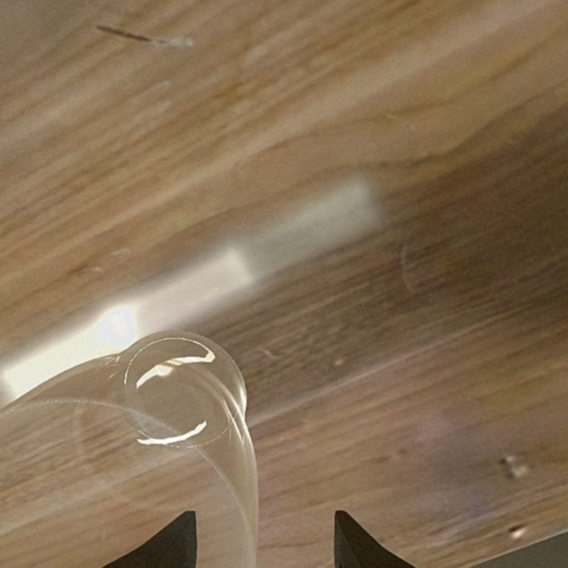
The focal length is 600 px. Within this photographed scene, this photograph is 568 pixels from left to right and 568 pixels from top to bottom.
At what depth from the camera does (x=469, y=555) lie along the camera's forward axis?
0.279m

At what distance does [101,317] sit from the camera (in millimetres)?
263

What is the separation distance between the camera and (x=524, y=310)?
25.0 centimetres

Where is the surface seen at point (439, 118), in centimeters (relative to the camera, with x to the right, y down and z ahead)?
(6.1, -6.5, 23.4)

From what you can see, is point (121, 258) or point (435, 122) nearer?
point (435, 122)

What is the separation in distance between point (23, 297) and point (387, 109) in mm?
174

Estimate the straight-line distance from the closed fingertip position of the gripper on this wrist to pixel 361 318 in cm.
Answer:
10.9

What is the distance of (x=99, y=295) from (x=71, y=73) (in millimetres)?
92

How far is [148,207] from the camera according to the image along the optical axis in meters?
0.250

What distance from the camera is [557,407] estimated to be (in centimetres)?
25.9

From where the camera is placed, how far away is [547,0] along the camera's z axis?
221mm

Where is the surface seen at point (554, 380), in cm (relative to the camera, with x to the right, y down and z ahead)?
(11.6, 4.1, 25.6)

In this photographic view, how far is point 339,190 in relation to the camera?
0.243 meters

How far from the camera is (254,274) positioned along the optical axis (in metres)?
0.254

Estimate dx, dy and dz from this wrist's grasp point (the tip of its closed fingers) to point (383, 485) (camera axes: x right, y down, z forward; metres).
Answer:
(0.051, 0.023, 0.105)

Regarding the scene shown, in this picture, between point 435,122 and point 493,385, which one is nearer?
point 435,122

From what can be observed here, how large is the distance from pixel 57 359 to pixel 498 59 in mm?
223

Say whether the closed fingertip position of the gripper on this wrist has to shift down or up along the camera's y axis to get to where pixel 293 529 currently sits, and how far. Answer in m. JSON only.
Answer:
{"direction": "down", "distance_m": 0.046}

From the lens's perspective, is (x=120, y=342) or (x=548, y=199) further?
(x=120, y=342)

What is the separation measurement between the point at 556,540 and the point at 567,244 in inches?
48.46

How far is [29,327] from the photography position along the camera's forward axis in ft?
0.874

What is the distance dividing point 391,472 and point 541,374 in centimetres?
7.9

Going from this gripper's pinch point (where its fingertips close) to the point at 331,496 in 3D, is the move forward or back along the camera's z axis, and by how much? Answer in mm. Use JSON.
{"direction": "forward", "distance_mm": 108}

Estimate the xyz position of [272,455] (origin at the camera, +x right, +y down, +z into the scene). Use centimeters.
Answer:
(-0.5, 7.9, 27.3)

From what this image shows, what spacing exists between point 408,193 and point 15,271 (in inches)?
6.74
